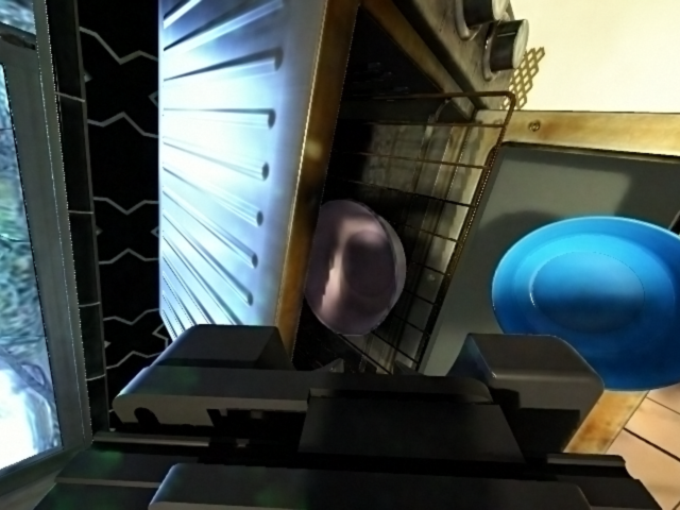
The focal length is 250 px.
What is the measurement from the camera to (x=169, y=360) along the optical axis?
4.7cm

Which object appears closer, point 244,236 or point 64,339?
point 244,236

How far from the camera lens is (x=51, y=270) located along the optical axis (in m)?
0.466

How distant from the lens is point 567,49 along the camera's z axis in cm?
22.1

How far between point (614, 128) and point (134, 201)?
23.83 inches

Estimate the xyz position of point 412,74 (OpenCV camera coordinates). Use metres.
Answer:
(0.055, -0.129, 0.172)

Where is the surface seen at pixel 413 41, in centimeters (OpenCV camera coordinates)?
(4.7, -12.9, 14.6)

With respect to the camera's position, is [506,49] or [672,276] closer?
[672,276]

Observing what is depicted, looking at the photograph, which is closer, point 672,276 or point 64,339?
point 672,276

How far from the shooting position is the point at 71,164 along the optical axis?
385 mm

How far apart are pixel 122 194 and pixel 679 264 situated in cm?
63.5

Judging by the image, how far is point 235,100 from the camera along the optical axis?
0.564 feet

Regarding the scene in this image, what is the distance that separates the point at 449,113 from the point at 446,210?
0.092 metres

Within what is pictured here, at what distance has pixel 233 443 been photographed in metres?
0.039

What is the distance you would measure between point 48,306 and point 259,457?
65.8 centimetres

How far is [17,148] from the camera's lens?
398 millimetres

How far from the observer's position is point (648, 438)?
0.754 m
